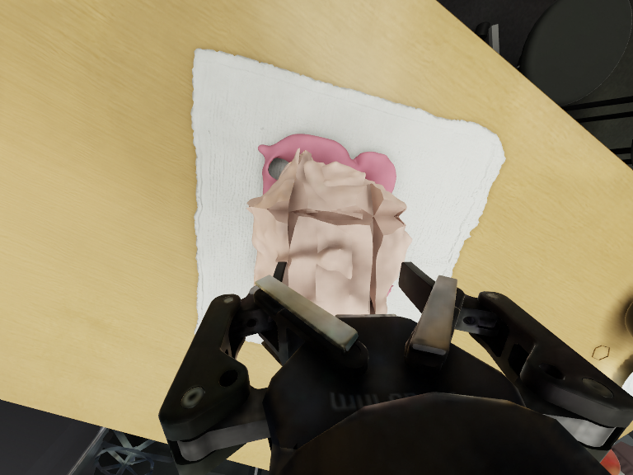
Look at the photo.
Tell me the horizontal and vertical moves to align the end effector with pixel [482, 117]. I need it in metres. Leave out the unit. Positive means left and up.
-0.202, +0.140
Which way and how far, horizontally and vertically, to line the fingers up with pixel [124, 303] in metres? Leave out the unit. Positive means left and up.
+0.342, -0.141
would 0.2 metres of forward travel leave the gripper short of pixel [124, 303]
Answer yes or no.
No.
